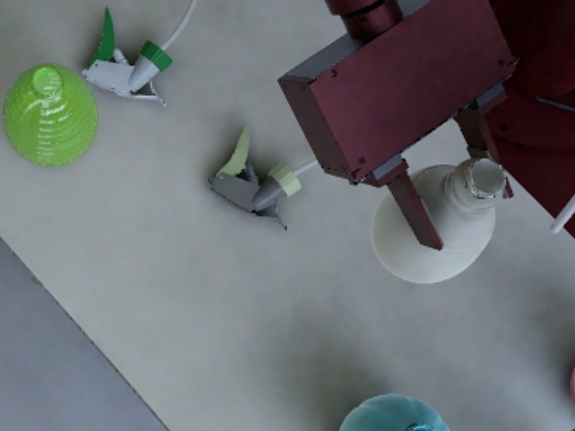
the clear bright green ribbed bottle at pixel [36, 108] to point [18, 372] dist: 537 millimetres
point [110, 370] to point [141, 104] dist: 447 millimetres
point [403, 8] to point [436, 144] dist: 355 millimetres
